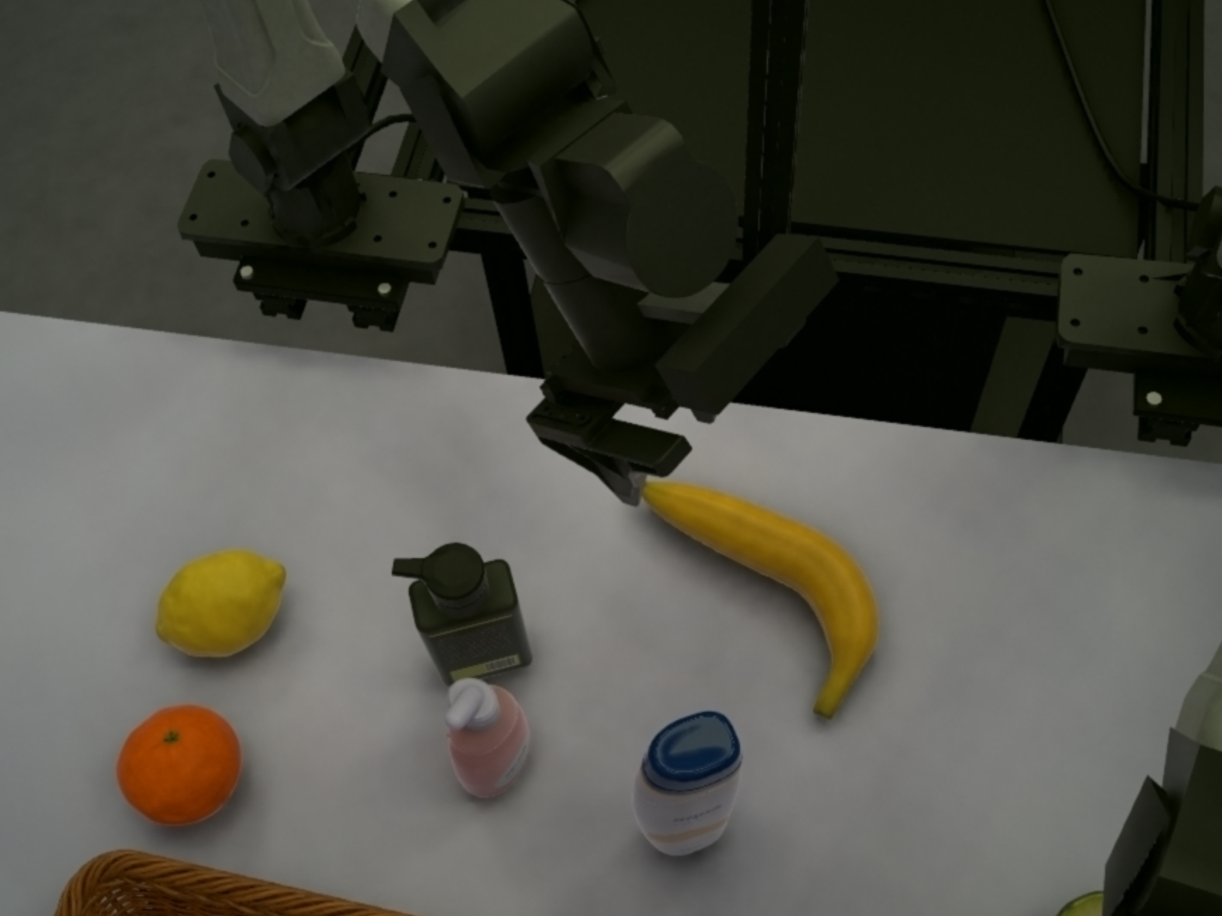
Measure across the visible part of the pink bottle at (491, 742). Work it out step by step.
Real size ~ 5.4 cm
Endpoints: (458, 778), (522, 711)
Size in pixels = sqrt((522 - 458)**2 + (778 - 711)**2) = 93 px
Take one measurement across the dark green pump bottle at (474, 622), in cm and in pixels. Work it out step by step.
Real size ~ 6.0 cm
Endpoints: (421, 637), (521, 610)
Size in pixels = sqrt((521 - 421)**2 + (637 - 610)**2) = 104 px
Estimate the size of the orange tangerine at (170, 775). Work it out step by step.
Real size ~ 7.3 cm
Endpoints: (136, 810), (226, 720)
Size in pixels = sqrt((226 - 136)**2 + (810 - 720)**2) = 127 px
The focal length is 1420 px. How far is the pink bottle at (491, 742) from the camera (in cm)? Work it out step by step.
Depth = focal length * real size / size in pixels = 1420 * 5.4 / 93 = 82.5 cm
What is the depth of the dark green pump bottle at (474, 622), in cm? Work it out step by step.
Depth = focal length * real size / size in pixels = 1420 * 6.0 / 104 = 81.9 cm
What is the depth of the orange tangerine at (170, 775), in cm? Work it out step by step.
Depth = focal length * real size / size in pixels = 1420 * 7.3 / 127 = 81.6 cm
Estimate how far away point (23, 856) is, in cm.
87.5
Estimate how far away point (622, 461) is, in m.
0.731
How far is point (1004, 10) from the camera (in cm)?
110.0
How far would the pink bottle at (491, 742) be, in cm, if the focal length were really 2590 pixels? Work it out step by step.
Depth = focal length * real size / size in pixels = 2590 * 5.4 / 93 = 150.4 cm
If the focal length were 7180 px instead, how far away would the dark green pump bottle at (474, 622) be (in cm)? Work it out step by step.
Depth = focal length * real size / size in pixels = 7180 * 6.0 / 104 = 414.2 cm
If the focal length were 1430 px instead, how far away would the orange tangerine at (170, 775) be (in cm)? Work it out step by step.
Depth = focal length * real size / size in pixels = 1430 * 7.3 / 127 = 82.2 cm
